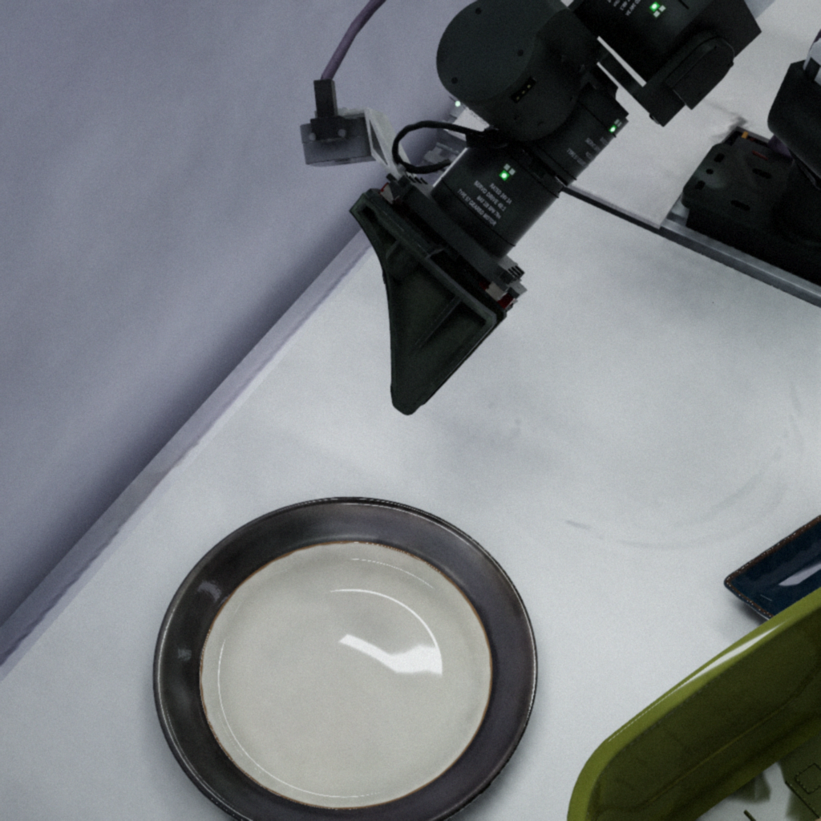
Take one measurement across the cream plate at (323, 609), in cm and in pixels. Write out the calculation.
Physical size ≈ 22.9 cm
Edge pixels: (153, 658), (537, 658)
Apparent size = 537 - 153 = 384 px
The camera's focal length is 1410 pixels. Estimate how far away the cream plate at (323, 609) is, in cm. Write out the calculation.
Distance = focal length × physical size / apparent size = 1410 × 22.9 / 384 = 84.1 cm
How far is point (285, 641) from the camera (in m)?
0.872
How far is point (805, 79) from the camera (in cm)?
93.9
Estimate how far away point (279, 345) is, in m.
1.051
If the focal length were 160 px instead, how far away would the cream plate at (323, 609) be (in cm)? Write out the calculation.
Distance = focal length × physical size / apparent size = 160 × 22.9 / 384 = 9.5 cm
